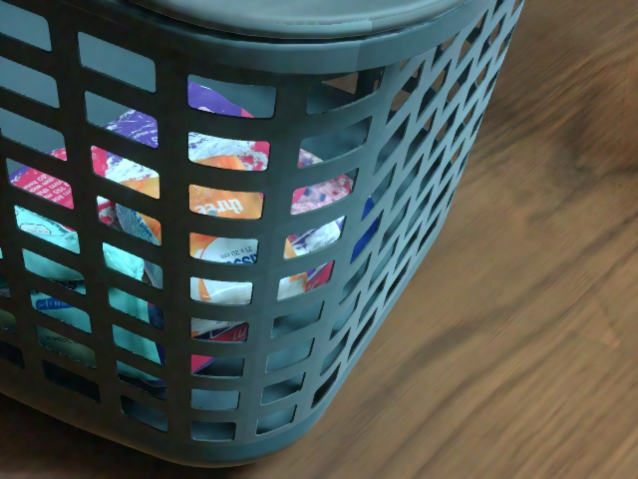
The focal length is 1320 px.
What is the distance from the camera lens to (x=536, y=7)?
0.836 metres

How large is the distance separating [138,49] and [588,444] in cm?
31.5

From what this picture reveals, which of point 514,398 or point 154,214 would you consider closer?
point 154,214

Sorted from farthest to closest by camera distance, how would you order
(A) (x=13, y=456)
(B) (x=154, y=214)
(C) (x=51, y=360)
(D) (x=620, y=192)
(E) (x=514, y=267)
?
(D) (x=620, y=192) > (E) (x=514, y=267) > (A) (x=13, y=456) > (C) (x=51, y=360) > (B) (x=154, y=214)

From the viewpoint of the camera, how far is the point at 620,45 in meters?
0.814

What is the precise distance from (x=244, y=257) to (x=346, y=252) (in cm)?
6.7

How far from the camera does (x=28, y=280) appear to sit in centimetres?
48.9

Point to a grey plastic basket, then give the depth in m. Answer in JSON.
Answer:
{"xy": [100, 75], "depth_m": 0.389}

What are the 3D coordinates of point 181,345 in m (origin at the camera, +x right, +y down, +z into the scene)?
(-0.049, 0.038, 0.473)

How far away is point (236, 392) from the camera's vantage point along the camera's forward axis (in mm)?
564

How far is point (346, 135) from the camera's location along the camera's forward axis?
2.259 feet

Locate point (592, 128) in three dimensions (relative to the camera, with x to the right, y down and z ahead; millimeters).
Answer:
(156, -63, 754)

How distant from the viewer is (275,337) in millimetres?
471

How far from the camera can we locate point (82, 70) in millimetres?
392

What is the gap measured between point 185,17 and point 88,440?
289mm

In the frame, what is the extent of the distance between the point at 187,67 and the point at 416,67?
0.082m

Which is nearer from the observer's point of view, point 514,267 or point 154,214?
point 154,214

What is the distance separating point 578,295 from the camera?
65.9 cm
